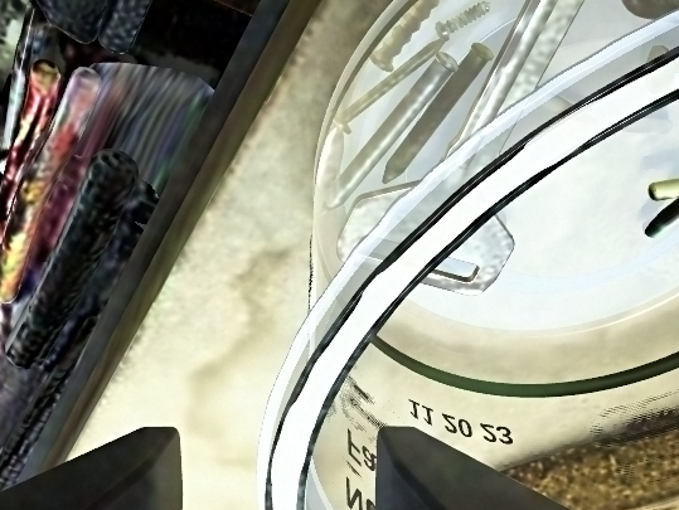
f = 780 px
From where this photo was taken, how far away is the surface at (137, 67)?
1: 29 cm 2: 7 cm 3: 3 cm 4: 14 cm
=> 1
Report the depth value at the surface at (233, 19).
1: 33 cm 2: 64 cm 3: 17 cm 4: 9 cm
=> 1
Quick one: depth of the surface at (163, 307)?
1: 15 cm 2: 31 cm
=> 1
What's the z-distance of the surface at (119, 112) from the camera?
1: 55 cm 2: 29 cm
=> 2
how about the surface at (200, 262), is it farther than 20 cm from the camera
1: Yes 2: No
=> 2
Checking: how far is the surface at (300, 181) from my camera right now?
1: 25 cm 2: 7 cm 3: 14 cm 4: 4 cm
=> 3
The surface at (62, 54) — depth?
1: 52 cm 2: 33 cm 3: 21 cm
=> 2
